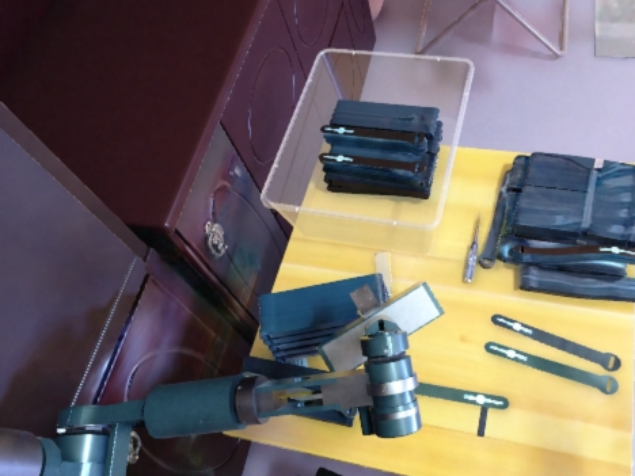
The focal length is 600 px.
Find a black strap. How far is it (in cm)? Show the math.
Position in the image: (592, 357)
Opposite edges: (494, 314), (619, 366)
Size in the image = √((619 − 494)² + (366 − 314)²) = 135 px
Actual size ≈ 20.0 cm
Depth = focal length × actual size ÷ size in the image = 600 × 20.0 ÷ 135 = 88.9 cm
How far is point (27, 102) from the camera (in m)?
1.078
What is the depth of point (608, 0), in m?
2.024
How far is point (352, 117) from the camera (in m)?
1.139
